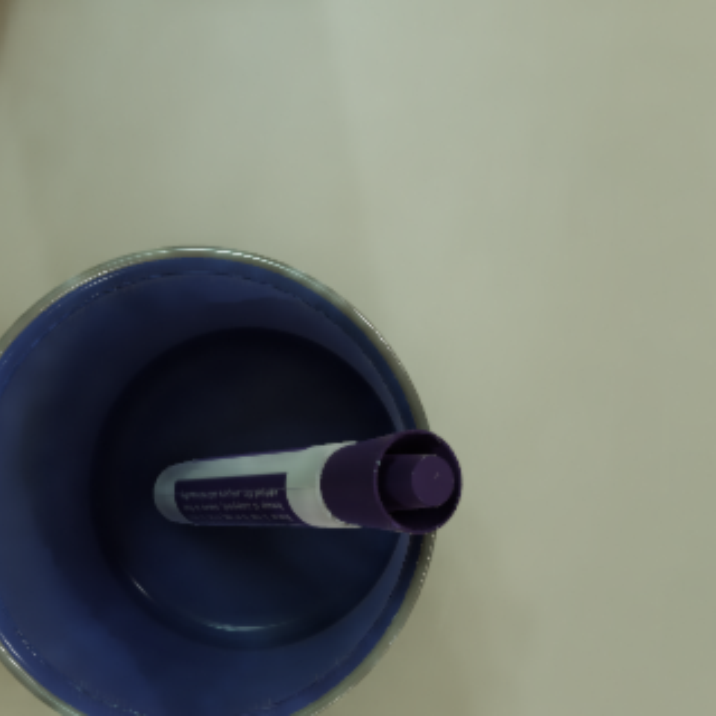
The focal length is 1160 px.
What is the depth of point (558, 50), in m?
0.318
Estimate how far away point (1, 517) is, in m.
0.247
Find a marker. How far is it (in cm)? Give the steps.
Pixel: (211, 495)
Edges: (254, 452), (257, 525)
Apparent size = √((257 − 254)² + (525 − 452)²) = 73 px
Real size ≈ 1.6 cm
Depth = focal length × real size / apparent size = 1160 × 1.6 / 73 = 25.4 cm
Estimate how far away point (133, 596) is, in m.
0.307
